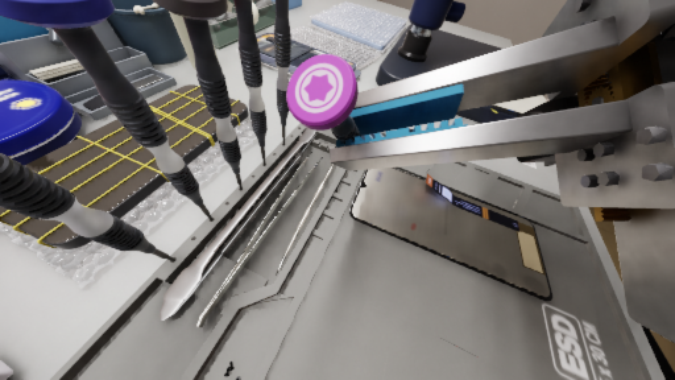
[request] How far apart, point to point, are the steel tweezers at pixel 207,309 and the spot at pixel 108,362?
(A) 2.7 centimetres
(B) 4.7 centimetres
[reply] (B)
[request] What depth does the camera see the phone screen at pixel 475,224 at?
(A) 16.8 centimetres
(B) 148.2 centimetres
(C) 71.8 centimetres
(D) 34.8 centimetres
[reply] (A)
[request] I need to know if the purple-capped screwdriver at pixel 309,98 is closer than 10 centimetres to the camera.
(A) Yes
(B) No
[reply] (A)
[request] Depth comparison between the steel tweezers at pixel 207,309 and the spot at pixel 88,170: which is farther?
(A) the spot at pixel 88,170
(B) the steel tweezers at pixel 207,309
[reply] (A)
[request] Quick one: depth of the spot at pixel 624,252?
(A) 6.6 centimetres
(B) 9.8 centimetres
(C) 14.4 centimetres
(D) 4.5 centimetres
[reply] (A)
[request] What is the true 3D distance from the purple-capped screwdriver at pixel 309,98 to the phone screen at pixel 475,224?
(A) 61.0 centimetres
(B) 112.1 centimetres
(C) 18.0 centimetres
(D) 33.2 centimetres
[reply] (C)
